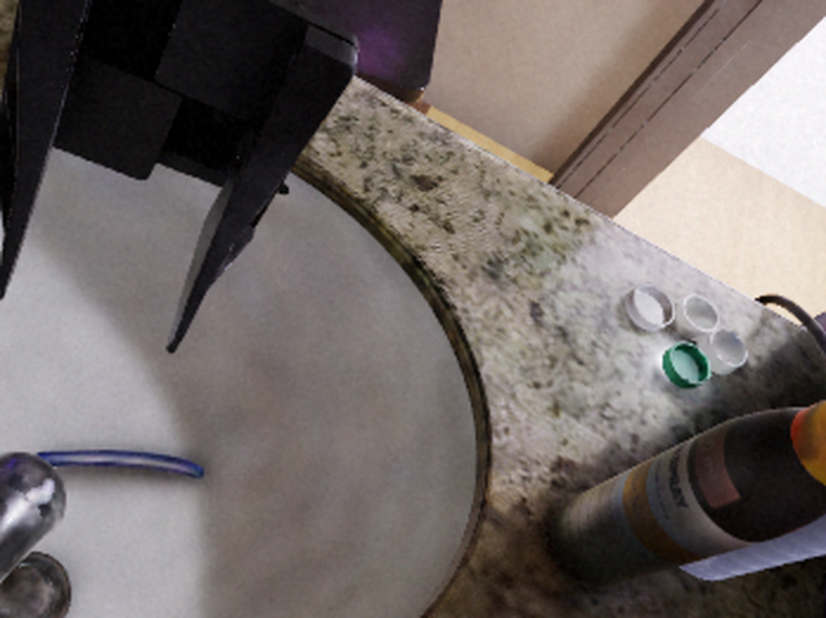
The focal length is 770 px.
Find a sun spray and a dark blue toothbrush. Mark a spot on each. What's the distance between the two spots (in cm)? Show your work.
Sun spray: at (685, 522), depth ≈ 34.5 cm
Dark blue toothbrush: at (133, 458), depth ≈ 51.8 cm
Gap in the image plane ≈ 29.1 cm
Depth gap = 51.8 - 34.5 = 17.3 cm
Total distance = √(gap in the image plane² + depth gap²) = √(29.1² + 17.3²) = 33.9 cm
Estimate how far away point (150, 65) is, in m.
0.30
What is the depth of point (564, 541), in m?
0.43
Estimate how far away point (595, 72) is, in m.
1.59
